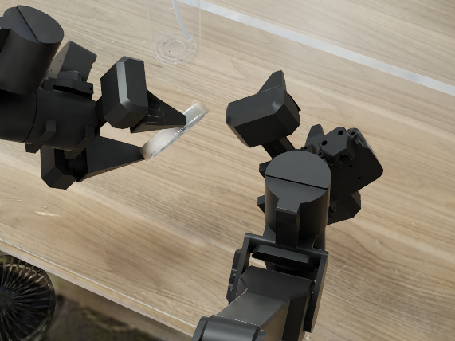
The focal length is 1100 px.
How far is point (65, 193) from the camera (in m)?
1.330
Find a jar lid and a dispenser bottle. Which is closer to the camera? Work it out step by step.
Jar lid: pixel (195, 111), depth ≈ 114.7 cm
Dispenser bottle: pixel (178, 29), depth ≈ 141.1 cm
Comparison: 114.7 < 141.1
Answer: jar lid
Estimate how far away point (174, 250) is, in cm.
128.3
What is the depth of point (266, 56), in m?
1.484
